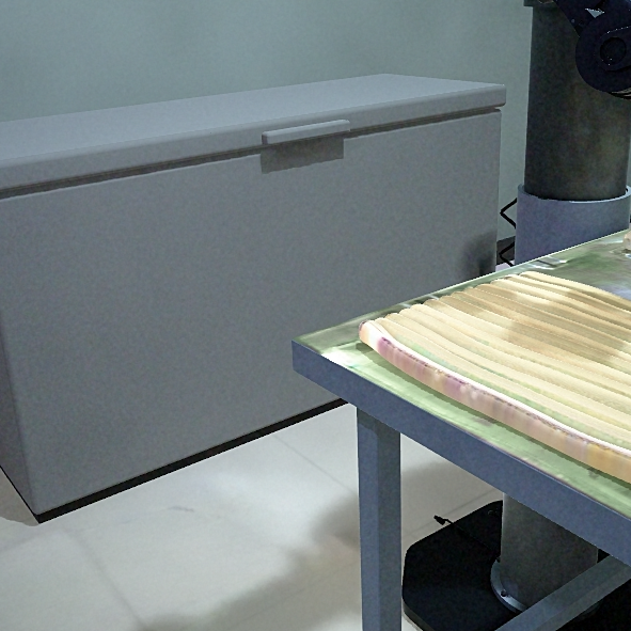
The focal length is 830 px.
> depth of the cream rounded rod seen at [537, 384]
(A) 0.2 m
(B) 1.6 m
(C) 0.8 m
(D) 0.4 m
C
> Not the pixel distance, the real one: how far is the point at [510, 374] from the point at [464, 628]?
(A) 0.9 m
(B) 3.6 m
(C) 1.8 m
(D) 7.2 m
A
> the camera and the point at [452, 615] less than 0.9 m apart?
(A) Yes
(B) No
B
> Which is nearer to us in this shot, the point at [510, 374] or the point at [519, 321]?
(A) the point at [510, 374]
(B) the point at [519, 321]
A
